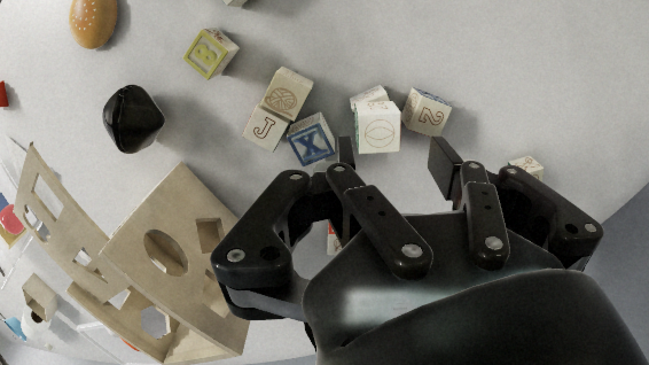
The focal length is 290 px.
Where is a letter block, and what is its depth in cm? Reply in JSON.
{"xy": [268, 132], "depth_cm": 23.5}
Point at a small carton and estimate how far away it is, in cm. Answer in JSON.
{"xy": [36, 290], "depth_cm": 40.7}
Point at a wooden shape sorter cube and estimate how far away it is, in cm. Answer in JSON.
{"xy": [182, 249], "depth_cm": 21.8}
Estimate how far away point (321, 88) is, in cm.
25.1
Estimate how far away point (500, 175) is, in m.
0.116
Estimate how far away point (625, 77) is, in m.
0.224
